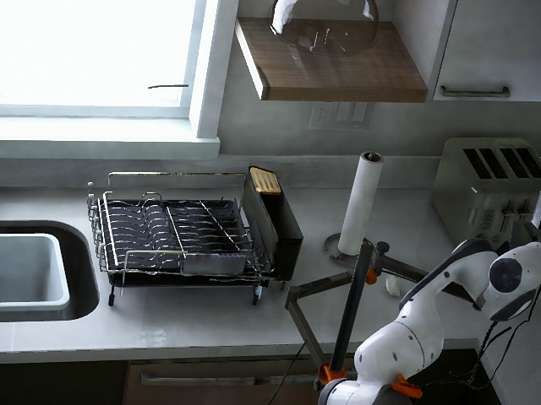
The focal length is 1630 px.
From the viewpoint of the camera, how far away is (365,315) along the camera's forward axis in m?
4.081

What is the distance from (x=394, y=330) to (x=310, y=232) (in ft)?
3.923

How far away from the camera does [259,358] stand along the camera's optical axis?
13.012 feet

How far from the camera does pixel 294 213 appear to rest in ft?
14.395

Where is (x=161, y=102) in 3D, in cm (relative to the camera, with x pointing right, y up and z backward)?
(-29.0, 26.7, -436.2)

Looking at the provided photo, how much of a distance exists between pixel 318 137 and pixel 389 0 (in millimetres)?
444

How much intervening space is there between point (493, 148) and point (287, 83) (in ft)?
2.584

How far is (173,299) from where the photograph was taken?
4009mm

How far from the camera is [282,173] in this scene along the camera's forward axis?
443.7cm

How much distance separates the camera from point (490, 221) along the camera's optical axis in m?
4.314

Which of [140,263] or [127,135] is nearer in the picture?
[140,263]

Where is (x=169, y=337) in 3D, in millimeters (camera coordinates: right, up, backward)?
(-241, -323, -3890)

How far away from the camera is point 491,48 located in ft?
12.996

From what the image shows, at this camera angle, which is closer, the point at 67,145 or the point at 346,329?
the point at 346,329

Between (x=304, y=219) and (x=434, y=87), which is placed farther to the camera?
(x=304, y=219)

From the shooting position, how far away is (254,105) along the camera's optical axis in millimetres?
4305

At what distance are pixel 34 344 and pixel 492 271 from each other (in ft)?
3.784
